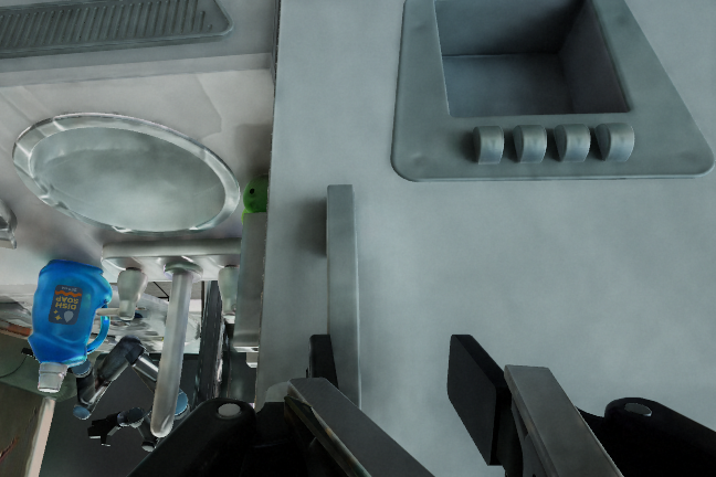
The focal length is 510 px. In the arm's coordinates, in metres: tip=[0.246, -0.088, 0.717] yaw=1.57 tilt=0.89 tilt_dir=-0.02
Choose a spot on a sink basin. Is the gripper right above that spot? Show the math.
Sink basin: at (114, 166)
Spot straight below the gripper: above the picture
Offset right in the picture ≈ -0.194 m
Offset up in the picture ≈ -0.205 m
Picture right, in the arm's axes = (cos(yaw), sin(yaw)) = (cos(1.57), sin(1.57)) = (0.001, 1.000)
Picture up, in the arm's axes = (-sin(yaw), cos(yaw)) = (-1.000, 0.001)
Move = offset right × picture right + offset up × picture up = -0.194 × (0.001, 1.000) + (-0.205) × (-1.000, 0.001) = (0.205, -0.194) m
Target = tip + move = (0.246, -0.088) + (0.205, -0.194) = (0.451, -0.282) m
Distance to move = √(0.205² + (-0.194)²) = 0.282 m
Lined up (within 0.02 m)? 0.282 ≥ 0.02, so no
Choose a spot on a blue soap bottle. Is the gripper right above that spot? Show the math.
Blue soap bottle: at (65, 313)
Spot straight below the gripper: above the picture
Offset right in the picture ≈ -0.256 m
Offset up in the picture ≈ -0.310 m
Picture right, in the arm's axes = (cos(yaw), sin(yaw)) = (cos(1.57), sin(1.57)) = (0.001, 1.000)
Picture up, in the arm's axes = (-sin(yaw), cos(yaw)) = (-1.000, 0.001)
Move = offset right × picture right + offset up × picture up = -0.256 × (0.001, 1.000) + (-0.310) × (-1.000, 0.001) = (0.310, -0.256) m
Target = tip + move = (0.246, -0.088) + (0.310, -0.256) = (0.556, -0.344) m
Distance to move = √(0.310² + (-0.256)²) = 0.402 m
Lined up (within 0.02 m)? 0.402 ≥ 0.02, so no
